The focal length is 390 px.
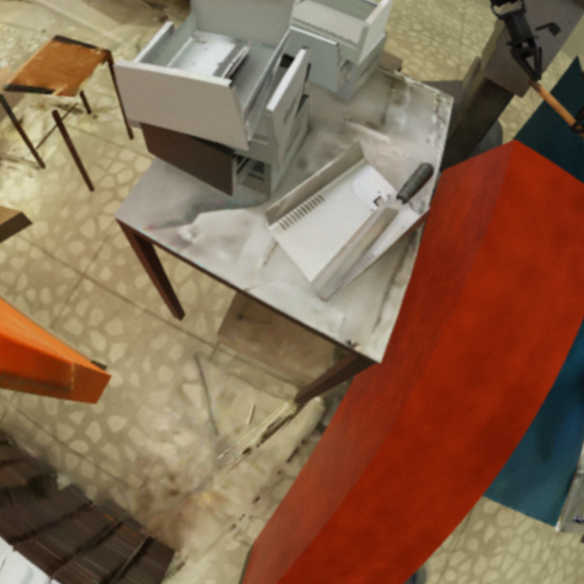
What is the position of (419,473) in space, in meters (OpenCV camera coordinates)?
(0.242, 0.339, 0.643)

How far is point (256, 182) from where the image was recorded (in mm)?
666

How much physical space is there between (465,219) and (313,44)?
452 millimetres

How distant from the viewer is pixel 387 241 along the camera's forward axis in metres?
0.708

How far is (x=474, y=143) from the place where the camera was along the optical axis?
4.168 feet

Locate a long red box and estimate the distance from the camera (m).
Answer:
(406, 428), 0.628 m

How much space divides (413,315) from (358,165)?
329mm

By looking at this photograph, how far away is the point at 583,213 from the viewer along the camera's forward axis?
0.537m

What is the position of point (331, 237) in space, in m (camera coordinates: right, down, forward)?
(0.072, -0.099, 0.694)

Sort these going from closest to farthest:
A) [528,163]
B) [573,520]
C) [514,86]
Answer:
1. [528,163]
2. [573,520]
3. [514,86]

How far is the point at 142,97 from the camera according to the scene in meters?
0.465

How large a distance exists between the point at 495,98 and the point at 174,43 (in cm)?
104.6

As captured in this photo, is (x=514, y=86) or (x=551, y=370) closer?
(x=551, y=370)

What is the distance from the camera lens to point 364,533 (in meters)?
0.678

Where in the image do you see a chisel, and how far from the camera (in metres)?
(418, 179), 0.724 metres

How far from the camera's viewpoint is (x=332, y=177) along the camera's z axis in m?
0.716

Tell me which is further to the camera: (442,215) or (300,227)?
(442,215)

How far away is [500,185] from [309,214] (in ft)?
1.134

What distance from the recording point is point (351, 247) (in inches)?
27.30
